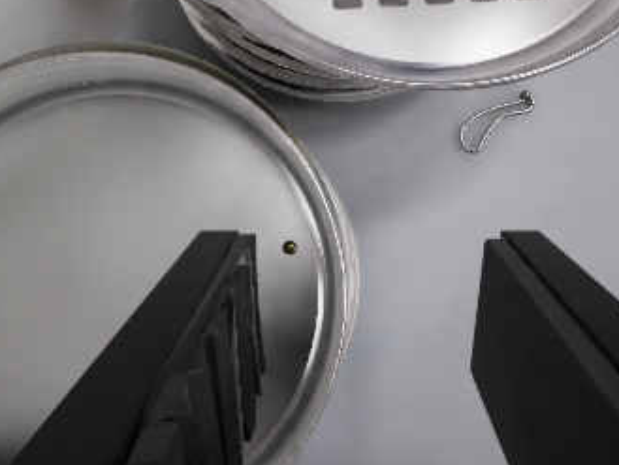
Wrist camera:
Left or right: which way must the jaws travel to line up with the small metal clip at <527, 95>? right
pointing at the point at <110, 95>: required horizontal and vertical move left 7.9 centimetres; up 2.8 centimetres
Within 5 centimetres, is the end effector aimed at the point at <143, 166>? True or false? false
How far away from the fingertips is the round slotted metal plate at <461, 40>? 7.9 centimetres
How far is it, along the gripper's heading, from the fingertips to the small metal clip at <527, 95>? 15.1 centimetres
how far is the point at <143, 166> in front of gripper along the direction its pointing 7.2 centimetres
